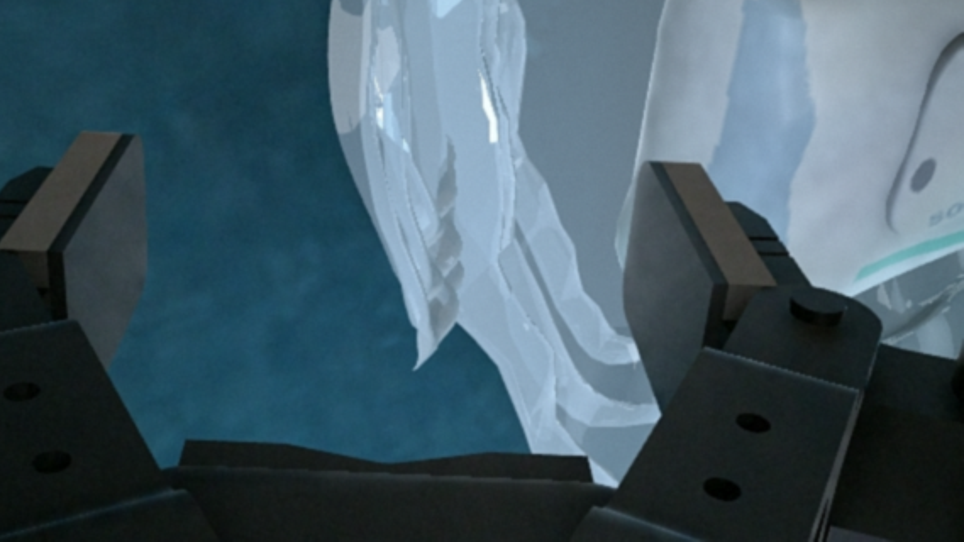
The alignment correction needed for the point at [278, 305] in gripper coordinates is 3.1 centimeters to the left and 8.5 centimeters down.
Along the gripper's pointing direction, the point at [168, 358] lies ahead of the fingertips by 11.8 centimeters.
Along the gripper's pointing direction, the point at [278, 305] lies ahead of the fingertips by 13.4 centimeters.
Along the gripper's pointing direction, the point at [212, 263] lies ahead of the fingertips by 12.5 centimeters.
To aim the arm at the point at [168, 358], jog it 5.8 centimeters to the left and 9.1 centimeters down.
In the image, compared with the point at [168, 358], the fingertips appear higher.
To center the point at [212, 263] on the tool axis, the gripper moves 4.6 centimeters to the left and 6.8 centimeters down.
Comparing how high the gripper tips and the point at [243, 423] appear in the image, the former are higher.
